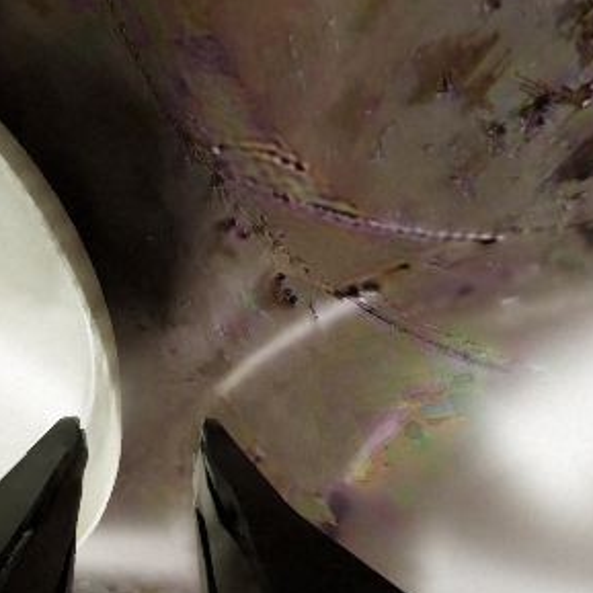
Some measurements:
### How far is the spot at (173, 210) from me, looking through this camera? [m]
It's 0.101 metres away.

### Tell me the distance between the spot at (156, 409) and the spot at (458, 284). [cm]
Roughly 7.7 centimetres in a straight line.

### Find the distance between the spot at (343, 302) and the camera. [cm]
Close to 10.9 centimetres.

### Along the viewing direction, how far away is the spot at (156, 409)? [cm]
Looks like 12.6 centimetres.

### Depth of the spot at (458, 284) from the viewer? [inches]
I'd estimate 4.2 inches.

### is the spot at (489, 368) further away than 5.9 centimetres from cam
yes

